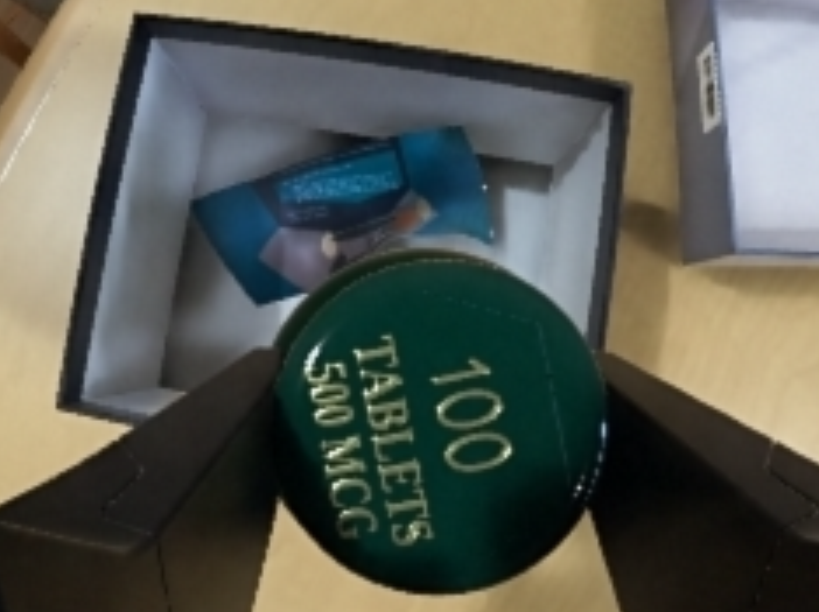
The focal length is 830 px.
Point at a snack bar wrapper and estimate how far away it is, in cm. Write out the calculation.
Position in the image: (285, 222)
Edges: (213, 251), (482, 178)
Apparent size = √((482 − 213)² + (251 − 178)²) = 279 px
True size ≈ 11.2 cm
Depth = focal length × true size / apparent size = 830 × 11.2 / 279 = 33.3 cm
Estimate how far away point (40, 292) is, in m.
0.336
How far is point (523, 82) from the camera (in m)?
0.241
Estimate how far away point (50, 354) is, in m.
0.333
